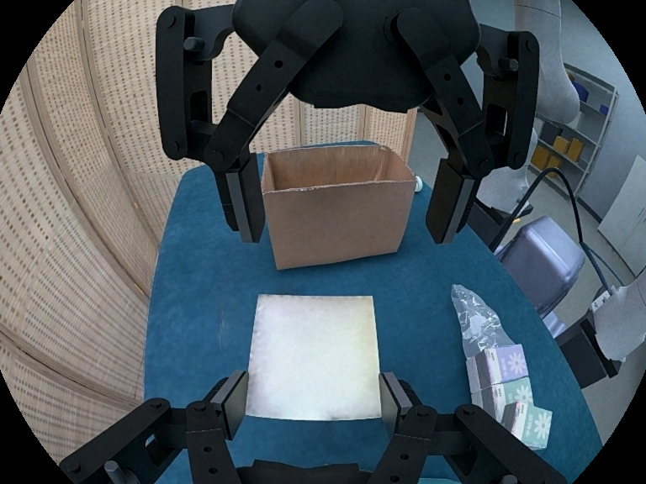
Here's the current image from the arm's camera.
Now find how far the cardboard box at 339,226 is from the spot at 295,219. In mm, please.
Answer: 69 mm
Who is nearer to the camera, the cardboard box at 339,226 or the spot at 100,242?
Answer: the cardboard box at 339,226
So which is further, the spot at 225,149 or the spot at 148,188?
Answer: the spot at 148,188
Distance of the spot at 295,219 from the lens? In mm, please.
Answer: 336 mm
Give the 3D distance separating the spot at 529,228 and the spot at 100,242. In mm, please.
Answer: 1430 mm
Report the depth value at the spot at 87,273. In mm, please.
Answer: 581 mm
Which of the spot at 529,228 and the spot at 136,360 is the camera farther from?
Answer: the spot at 136,360
